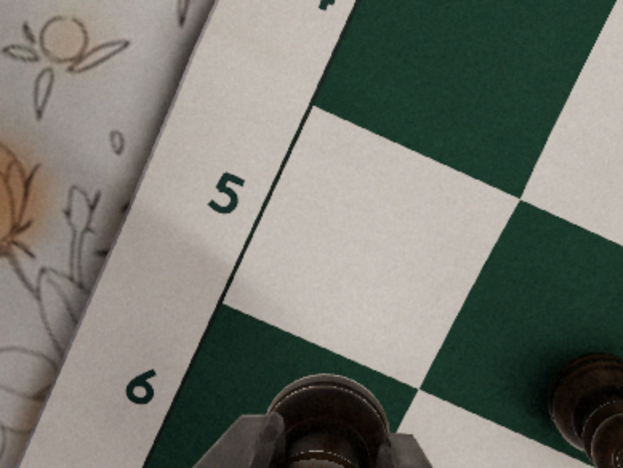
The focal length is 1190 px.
i need the depth for the spot at column 188, row 364
A rough figure will do. Don't use digits.
Eight inches.
Depth to the spot at column 53, row 321, please. A rough figure will do. Don't use digits.
Eight inches.
How far off is the spot at column 569, row 149 from the spot at column 575, row 425? A rough figure will do. Don't use digits.
Two inches.
How far does the camera sit from the spot at column 184, row 85? A rough figure will do. Don't use digits.
Eight inches.
Depth estimate for the spot at column 138, row 457, please. A rough figure will do. Don't use digits.
Eight inches.
What's the depth of the spot at column 226, row 154 in this frame? A rough figure will do. Don't use digits.
Eight inches.
